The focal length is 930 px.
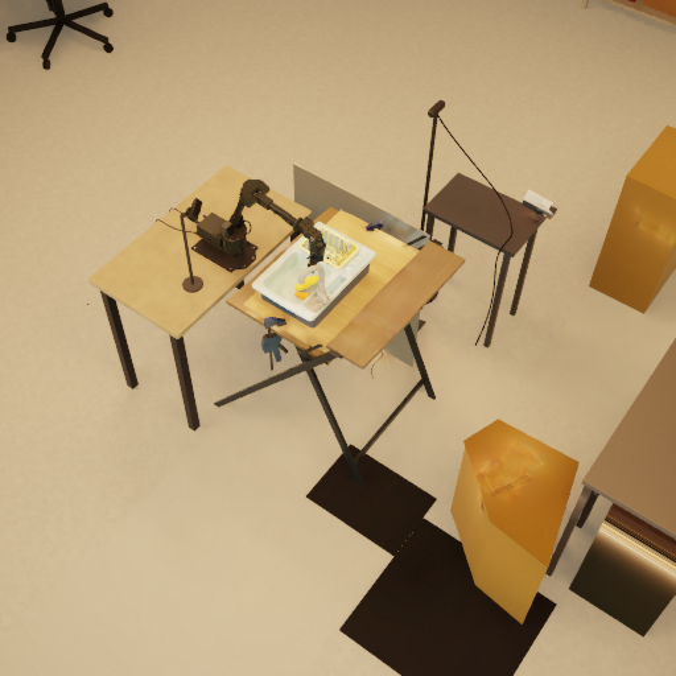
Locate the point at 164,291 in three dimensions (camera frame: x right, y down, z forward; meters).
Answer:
(-0.631, -0.170, 3.366)

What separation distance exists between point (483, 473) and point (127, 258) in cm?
152.5

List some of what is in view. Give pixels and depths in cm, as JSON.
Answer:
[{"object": "yellow dish rack", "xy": [341, 260], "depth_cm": 327.6}, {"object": "grey toy faucet", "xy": [320, 295], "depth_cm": 311.1}]

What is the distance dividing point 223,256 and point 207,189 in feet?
1.254

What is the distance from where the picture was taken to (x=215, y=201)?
11.998ft

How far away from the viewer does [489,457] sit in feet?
10.377

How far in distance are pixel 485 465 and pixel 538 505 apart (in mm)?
218

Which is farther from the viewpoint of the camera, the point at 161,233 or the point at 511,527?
the point at 161,233

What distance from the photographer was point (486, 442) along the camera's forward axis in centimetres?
319.9

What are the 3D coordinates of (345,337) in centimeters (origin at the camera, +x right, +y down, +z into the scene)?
(2.4, -0.2, 305.8)

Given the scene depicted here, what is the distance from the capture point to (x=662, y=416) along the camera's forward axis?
9.941 feet

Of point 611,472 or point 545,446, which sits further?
point 545,446

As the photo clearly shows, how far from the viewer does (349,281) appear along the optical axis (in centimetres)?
320.8

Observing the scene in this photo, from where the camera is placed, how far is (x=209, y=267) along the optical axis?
3.440 m

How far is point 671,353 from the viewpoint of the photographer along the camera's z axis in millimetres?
3192

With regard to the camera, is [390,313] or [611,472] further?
[390,313]

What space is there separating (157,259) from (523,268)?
1549 mm

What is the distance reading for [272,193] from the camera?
3.689 m
